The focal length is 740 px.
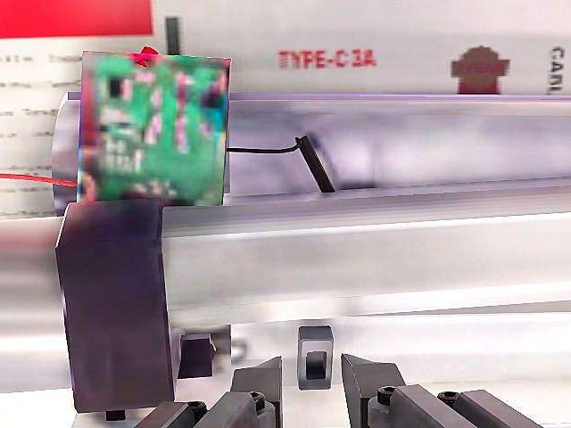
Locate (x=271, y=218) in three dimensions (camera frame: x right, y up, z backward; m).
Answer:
(-0.004, -0.001, -0.197)

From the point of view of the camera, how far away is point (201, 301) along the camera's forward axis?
194 millimetres

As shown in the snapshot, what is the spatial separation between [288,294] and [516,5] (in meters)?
0.12

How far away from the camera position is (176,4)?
0.23 meters

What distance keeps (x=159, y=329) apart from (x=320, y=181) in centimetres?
6.5

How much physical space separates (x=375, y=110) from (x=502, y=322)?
3.19 inches

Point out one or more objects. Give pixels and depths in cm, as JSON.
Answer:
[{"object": "green circuit board", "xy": [140, 109], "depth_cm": 20.2}, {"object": "small grey rectangular block", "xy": [309, 341], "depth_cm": 22.9}, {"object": "red wire", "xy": [10, 175], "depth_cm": 20.6}]

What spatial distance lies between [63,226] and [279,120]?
0.07m

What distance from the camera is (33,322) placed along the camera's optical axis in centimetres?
19.1

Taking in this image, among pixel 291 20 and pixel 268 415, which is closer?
pixel 268 415

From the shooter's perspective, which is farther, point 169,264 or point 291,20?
point 291,20

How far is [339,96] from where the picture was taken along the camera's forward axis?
21.6cm

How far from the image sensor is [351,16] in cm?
23.7

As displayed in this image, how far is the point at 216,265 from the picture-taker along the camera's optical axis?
0.635ft

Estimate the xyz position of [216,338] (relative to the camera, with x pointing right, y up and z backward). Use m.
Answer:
(-0.024, -0.043, -0.254)

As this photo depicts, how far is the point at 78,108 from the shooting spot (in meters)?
0.22

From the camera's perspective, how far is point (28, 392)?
26.3cm

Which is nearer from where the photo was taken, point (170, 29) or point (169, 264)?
point (169, 264)
